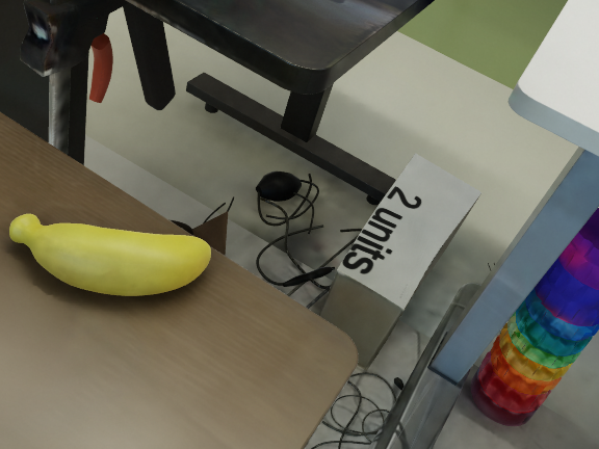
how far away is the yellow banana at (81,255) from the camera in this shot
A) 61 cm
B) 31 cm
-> B
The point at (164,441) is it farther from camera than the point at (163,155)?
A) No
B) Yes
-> A
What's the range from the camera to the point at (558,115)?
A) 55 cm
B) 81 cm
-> A
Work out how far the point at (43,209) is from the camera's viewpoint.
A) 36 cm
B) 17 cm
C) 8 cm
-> A
